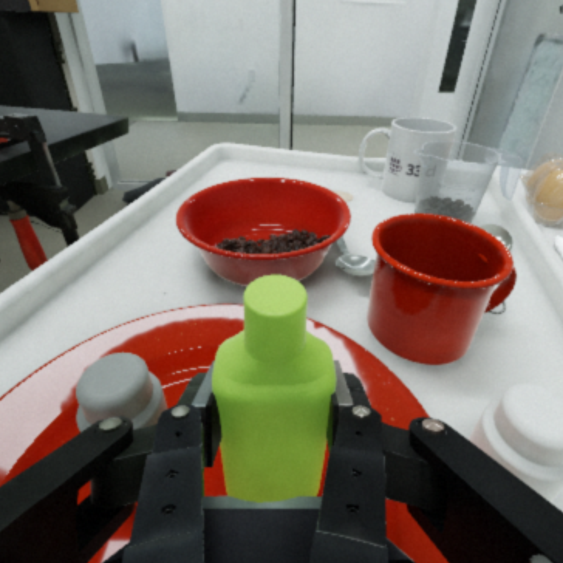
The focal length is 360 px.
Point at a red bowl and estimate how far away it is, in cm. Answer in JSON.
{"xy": [246, 200], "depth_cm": 41.0}
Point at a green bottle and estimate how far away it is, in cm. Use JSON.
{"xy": [274, 410], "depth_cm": 11.8}
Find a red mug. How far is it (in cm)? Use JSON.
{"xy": [435, 291], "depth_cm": 22.3}
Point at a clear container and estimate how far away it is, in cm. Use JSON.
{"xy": [450, 180], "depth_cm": 39.1}
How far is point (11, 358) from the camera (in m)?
0.259
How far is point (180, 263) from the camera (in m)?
0.361
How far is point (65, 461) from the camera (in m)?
0.088
